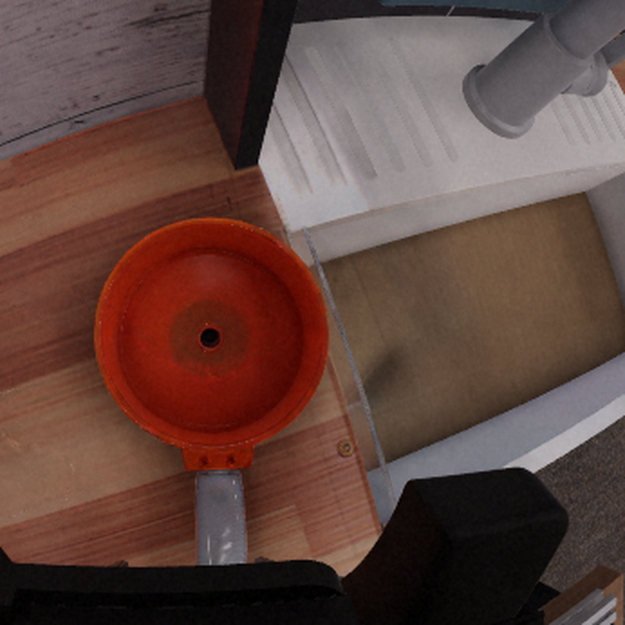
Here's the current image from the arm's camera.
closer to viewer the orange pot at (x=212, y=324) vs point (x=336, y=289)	the orange pot at (x=212, y=324)
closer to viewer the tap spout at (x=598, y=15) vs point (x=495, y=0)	the tap spout at (x=598, y=15)
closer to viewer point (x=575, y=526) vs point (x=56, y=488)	point (x=56, y=488)
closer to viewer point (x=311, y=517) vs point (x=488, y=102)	point (x=311, y=517)
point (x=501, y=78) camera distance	9.4 inches
